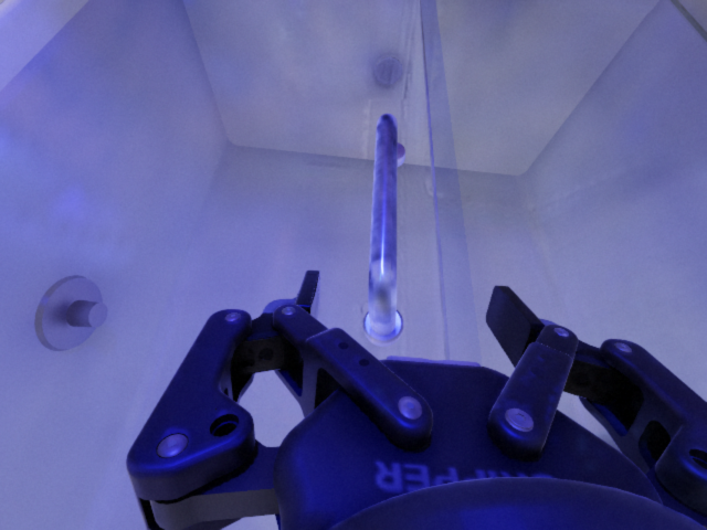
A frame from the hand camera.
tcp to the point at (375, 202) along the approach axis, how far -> 0.103 m
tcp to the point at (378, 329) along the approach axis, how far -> 0.050 m
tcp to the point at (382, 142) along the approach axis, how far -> 0.153 m
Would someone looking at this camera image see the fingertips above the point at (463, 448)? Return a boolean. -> true
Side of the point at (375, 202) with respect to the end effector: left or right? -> left
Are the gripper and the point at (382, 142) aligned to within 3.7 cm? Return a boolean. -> false
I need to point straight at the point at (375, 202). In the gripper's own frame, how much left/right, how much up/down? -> left by 0.012 m / up by 0.024 m
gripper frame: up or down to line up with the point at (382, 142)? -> up
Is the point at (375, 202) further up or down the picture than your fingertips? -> up
